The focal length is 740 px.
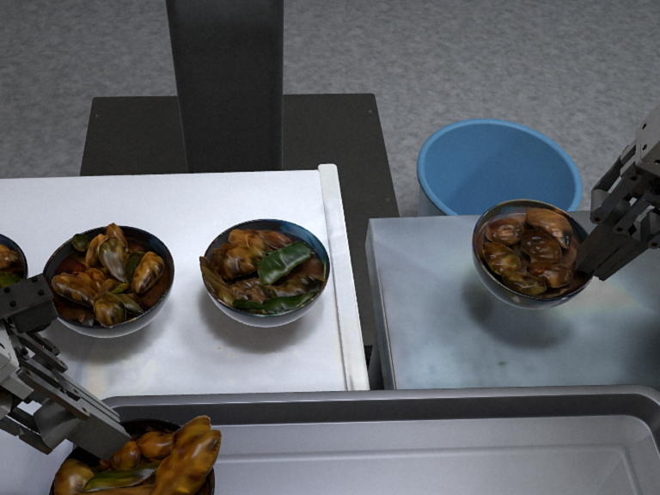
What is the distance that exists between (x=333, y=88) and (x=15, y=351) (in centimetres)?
186.7

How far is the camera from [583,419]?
61.1 centimetres

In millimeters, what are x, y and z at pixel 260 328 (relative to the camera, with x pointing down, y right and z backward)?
(72, -61, -653)

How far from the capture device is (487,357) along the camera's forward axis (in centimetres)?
64.7

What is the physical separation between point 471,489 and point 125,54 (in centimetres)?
199.1

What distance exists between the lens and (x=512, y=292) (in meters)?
0.598

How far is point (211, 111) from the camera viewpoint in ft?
3.257

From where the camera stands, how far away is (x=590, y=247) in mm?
603

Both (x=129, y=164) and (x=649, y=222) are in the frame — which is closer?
(x=649, y=222)

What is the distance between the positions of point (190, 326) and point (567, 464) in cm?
33.3

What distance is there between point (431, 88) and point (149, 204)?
1630 mm

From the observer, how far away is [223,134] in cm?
102.6

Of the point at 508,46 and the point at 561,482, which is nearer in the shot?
the point at 561,482

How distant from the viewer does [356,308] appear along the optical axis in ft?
2.206

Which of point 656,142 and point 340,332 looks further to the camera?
point 340,332

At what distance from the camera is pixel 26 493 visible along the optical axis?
54.8 cm

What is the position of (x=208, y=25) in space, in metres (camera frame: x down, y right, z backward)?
(-0.268, -0.147, -0.891)
